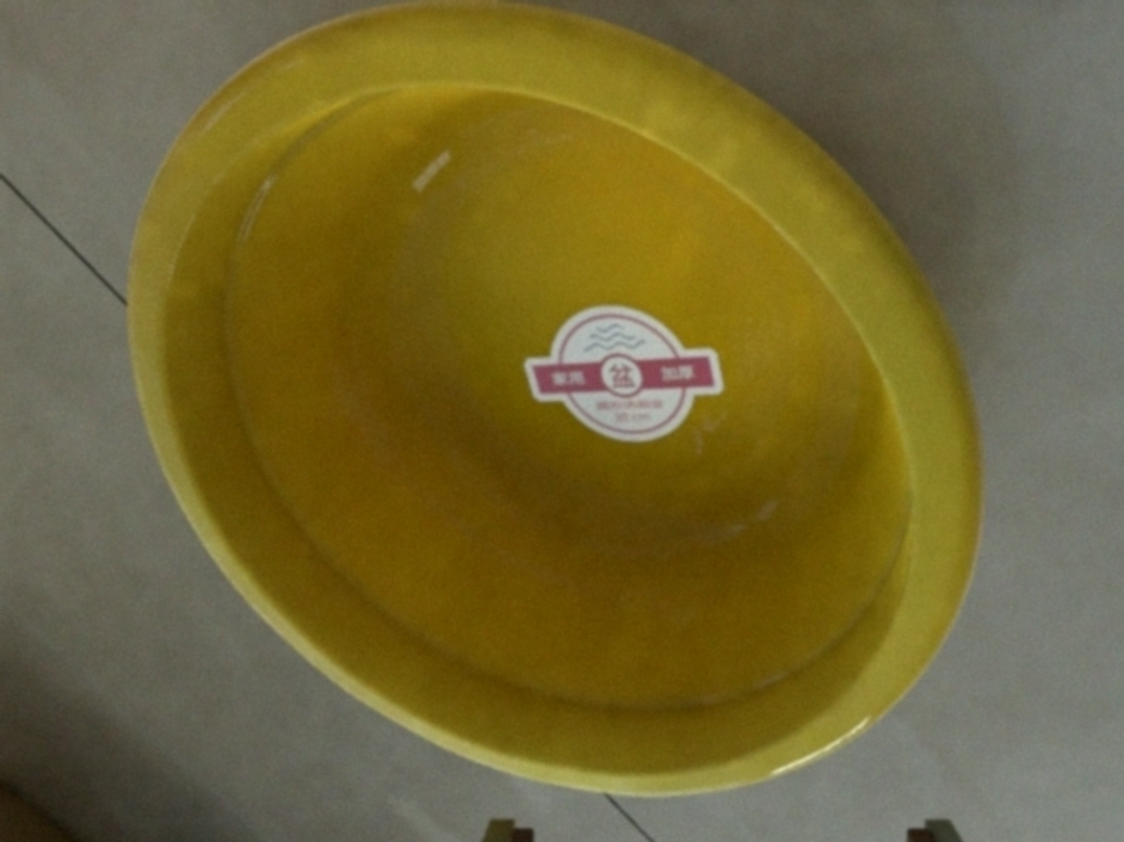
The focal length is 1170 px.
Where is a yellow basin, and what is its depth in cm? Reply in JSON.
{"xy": [586, 484], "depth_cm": 53.5}
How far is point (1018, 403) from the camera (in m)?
0.455
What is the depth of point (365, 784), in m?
0.725
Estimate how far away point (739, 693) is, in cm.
46.1
